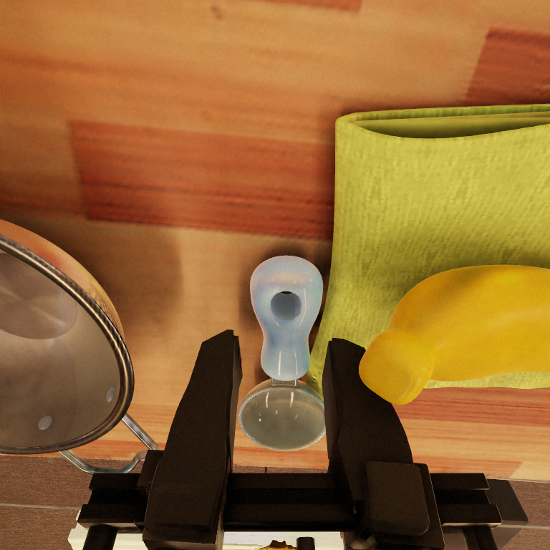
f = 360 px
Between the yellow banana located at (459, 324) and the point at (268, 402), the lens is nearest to the yellow banana located at (459, 324).
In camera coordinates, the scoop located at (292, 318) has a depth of 11 cm.
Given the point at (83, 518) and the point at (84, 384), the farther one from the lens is the point at (84, 384).
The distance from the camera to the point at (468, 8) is 8 cm.
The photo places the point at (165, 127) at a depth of 10 cm.
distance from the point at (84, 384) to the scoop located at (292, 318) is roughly 9 cm
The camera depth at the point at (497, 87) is 9 cm.
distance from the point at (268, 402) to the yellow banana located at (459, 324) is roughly 9 cm
